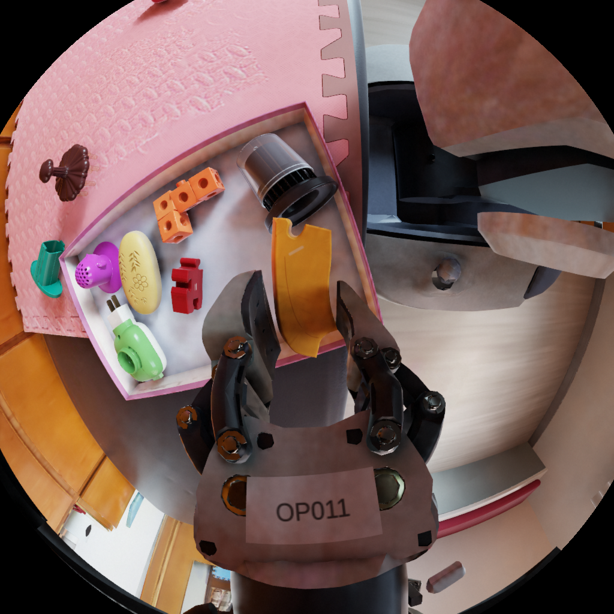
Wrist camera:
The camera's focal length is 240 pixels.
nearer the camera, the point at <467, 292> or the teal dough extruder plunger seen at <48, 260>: The teal dough extruder plunger seen at <48, 260>.
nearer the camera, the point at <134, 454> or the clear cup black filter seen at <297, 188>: The clear cup black filter seen at <297, 188>.
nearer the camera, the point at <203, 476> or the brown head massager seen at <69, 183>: The point at <203, 476>.
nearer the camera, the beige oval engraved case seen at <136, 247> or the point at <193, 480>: The beige oval engraved case seen at <136, 247>.
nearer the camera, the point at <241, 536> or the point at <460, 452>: The point at <241, 536>.
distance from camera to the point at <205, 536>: 42 millimeters.
